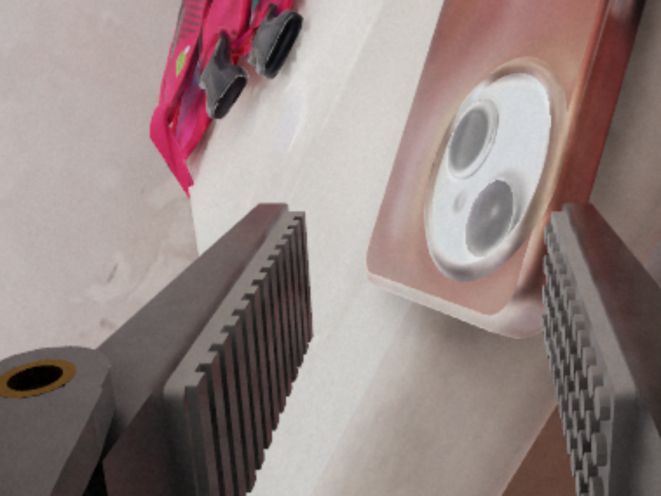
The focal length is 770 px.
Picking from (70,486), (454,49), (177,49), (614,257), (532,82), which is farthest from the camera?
(177,49)

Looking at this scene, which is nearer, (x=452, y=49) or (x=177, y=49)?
(x=452, y=49)

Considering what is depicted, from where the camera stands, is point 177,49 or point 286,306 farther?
point 177,49

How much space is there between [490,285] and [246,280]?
0.236 ft

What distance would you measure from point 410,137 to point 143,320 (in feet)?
0.45

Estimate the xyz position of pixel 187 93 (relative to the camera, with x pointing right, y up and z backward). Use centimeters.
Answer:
(-9.8, 10.9, -56.3)

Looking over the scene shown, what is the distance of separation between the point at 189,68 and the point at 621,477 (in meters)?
0.48

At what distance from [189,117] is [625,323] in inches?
19.08

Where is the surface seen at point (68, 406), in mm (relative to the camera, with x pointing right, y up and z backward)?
(-19, -12, -63)

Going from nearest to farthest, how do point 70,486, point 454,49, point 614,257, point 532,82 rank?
point 70,486 → point 614,257 → point 532,82 → point 454,49

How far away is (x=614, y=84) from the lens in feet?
0.48

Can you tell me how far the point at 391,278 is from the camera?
0.652ft

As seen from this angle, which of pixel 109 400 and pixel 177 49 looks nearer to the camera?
pixel 109 400

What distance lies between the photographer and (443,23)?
8.38 inches

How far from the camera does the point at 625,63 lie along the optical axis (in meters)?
0.15

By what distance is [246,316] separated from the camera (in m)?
0.09

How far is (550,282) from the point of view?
11.1 cm

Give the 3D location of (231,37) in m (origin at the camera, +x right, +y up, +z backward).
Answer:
(-0.055, 0.120, -0.450)

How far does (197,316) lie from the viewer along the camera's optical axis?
0.287ft

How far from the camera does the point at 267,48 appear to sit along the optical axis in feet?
1.27

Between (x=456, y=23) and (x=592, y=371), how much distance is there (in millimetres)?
150

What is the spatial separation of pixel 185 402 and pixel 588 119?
0.10 meters

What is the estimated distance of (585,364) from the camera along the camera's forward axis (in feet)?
0.26
